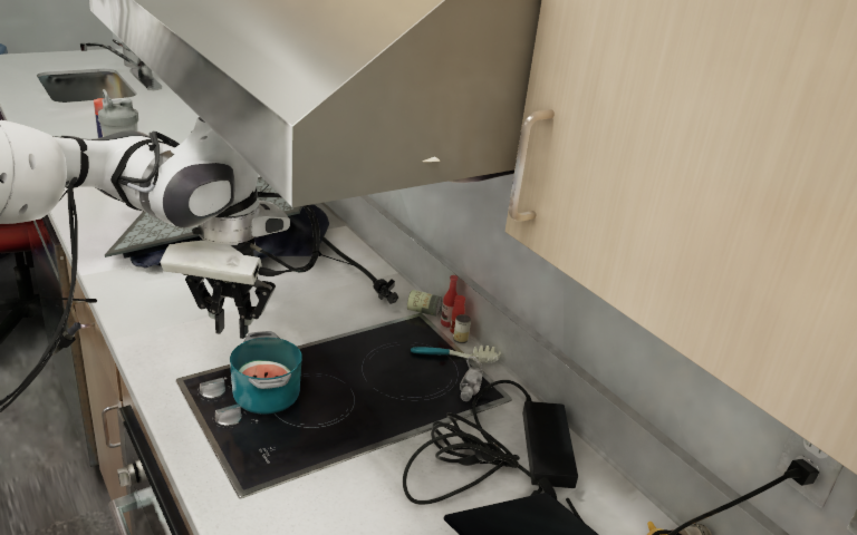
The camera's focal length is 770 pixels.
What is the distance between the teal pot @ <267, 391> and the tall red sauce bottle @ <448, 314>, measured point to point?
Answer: Just about 0.43 m.
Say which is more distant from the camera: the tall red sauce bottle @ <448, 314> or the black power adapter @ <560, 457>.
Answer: The tall red sauce bottle, I'd say.
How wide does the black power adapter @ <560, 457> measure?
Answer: It's about 0.07 m across.
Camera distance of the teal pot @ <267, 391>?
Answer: 1.21 m, roughly.
